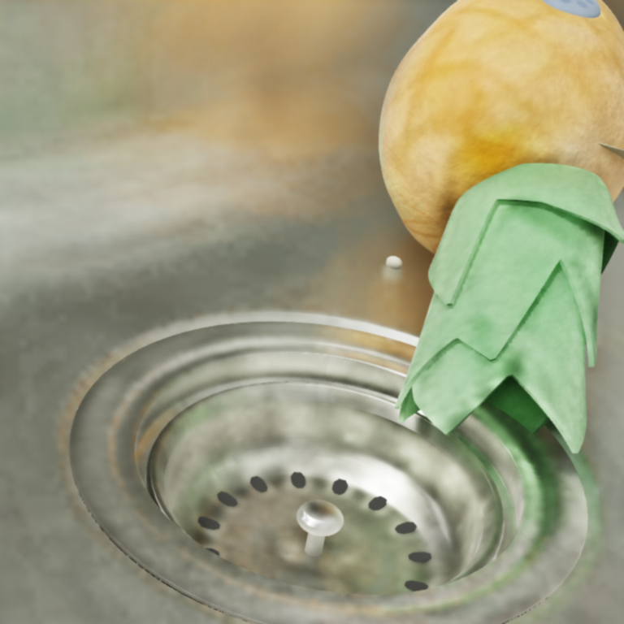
dist the spot at pixel (480, 162) to the spot at pixel (574, 340) (inches): 2.3
the spot at pixel (153, 483) depth value (inches): 10.5
depth reading for the spot at pixel (249, 309) (inches): 12.6
the spot at pixel (480, 162) depth (from camera) (inches): 12.6
